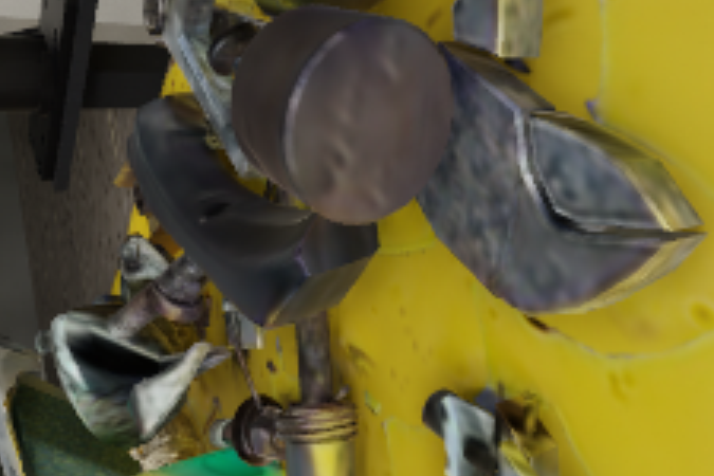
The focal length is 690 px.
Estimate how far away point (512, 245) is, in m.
0.166
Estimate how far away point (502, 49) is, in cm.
15.9
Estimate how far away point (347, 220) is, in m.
0.173
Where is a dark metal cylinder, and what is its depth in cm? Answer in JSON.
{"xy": [309, 74], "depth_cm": 15.7}
